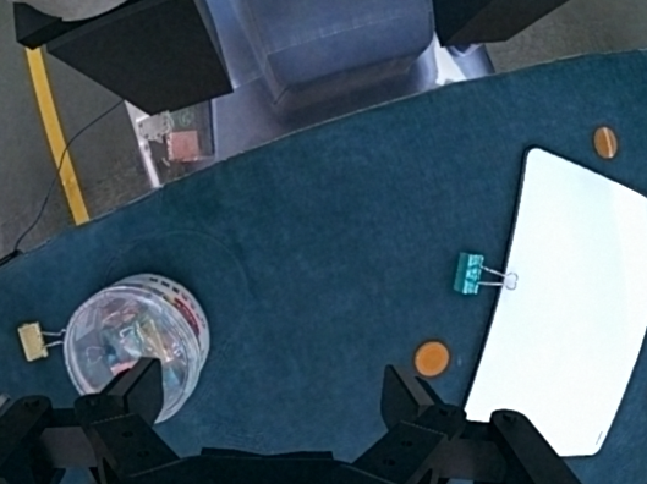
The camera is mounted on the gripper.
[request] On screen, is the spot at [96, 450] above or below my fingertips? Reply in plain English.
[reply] The spot at [96, 450] appears below the fingertips in the picture.
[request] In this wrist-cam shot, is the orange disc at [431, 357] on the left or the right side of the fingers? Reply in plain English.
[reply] To reach the orange disc at [431, 357], the hand has to go right.
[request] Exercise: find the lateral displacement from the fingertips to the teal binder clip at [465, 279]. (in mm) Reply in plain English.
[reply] The left/right displacement of the teal binder clip at [465, 279] relative to the tool tip is 153 millimeters to the right.
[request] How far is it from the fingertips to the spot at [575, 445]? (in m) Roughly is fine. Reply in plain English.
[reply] Distance from the claw tips to the spot at [575, 445] is estimated at 0.42 meters.
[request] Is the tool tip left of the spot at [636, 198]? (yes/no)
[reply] Yes.
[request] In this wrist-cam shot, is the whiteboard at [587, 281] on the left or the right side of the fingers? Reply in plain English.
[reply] In this image, the whiteboard at [587, 281] sits on the gripper's right.
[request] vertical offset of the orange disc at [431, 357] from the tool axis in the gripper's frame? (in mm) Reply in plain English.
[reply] The gripper's vertical error to the orange disc at [431, 357], expressed in its own frame, is 56 millimeters down.
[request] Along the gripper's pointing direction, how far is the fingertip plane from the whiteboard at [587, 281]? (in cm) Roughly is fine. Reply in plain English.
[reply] The remaining forward travel before the fingers are even with the whiteboard at [587, 281] is 17 centimeters.
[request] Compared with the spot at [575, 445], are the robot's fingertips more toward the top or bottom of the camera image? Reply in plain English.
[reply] The robot's fingertips are nearer the top of the camera image than the spot at [575, 445].
